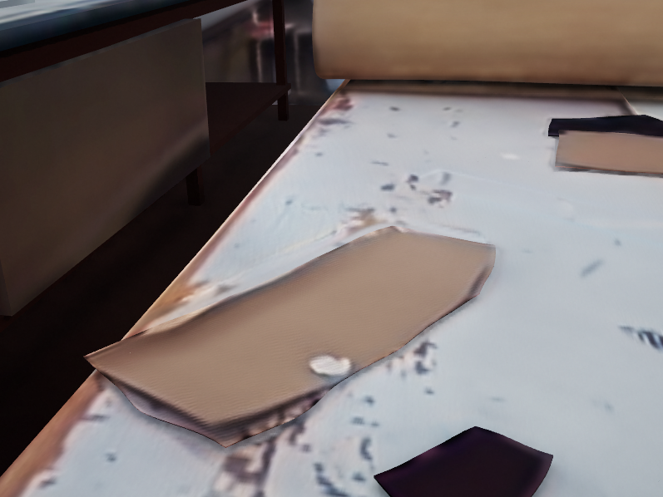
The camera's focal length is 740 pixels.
> Can you tell me whether pixel (494,20) or pixel (291,403) is closer to the camera? Format: JSON
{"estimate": "pixel (291,403)"}
> Is it the case that pixel (469,490) is closer to the camera than the brown scrap near (361,283)? Format: JSON
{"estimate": true}
> Is it the case that pixel (467,491) is closer to the camera than pixel (550,42)? Format: JSON
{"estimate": true}
> What depth would a depth sensor at the camera report for pixel (383,314)? Measure in centimeters. Format: JSON
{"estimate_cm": 36.8}
> Distance of pixel (141,410) from the lens? Measure in centimeters. Format: JSON
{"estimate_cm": 29.7}
